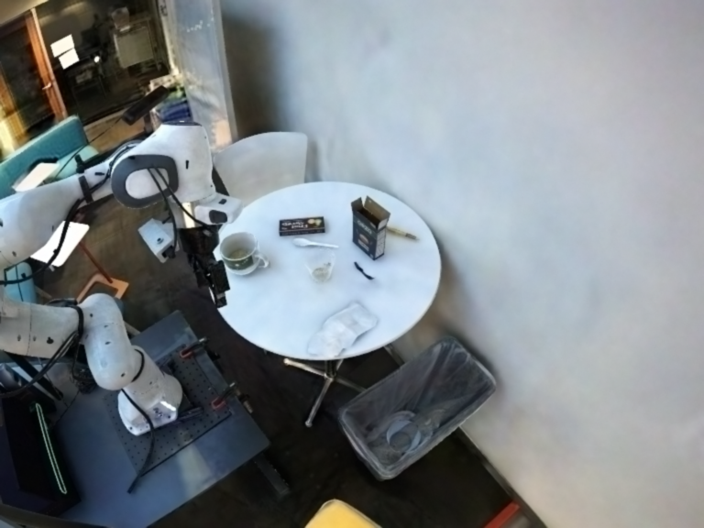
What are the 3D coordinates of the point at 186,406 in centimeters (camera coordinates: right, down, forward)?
(-47.9, 41.3, 91.9)

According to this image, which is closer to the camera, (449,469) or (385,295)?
(385,295)

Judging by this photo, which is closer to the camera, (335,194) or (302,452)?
(335,194)

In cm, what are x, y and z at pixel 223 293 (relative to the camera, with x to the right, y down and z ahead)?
(-23.7, 5.5, 63.8)

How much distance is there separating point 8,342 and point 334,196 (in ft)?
3.74

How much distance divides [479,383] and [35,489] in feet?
4.79

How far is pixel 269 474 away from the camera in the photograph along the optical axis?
153.8cm

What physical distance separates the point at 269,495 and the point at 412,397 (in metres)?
0.87

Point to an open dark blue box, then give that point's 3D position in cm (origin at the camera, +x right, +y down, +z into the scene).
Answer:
(367,236), at (4.6, -8.2, 110.1)

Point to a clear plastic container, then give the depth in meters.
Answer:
[316,258], 1.088 meters

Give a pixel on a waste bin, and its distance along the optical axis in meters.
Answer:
(447, 384), 1.406 meters

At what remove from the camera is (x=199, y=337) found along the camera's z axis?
2097 millimetres

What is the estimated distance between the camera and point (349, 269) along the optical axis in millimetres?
1114

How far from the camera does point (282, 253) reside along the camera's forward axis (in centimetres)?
115.2

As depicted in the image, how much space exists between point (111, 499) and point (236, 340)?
4.545 feet

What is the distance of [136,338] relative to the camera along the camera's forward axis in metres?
1.10

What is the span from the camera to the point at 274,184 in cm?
179.9

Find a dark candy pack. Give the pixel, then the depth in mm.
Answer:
[304, 223], 1219 mm

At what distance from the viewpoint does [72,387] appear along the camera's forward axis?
94.7cm

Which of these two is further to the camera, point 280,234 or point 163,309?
point 163,309

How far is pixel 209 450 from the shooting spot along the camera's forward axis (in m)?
0.88
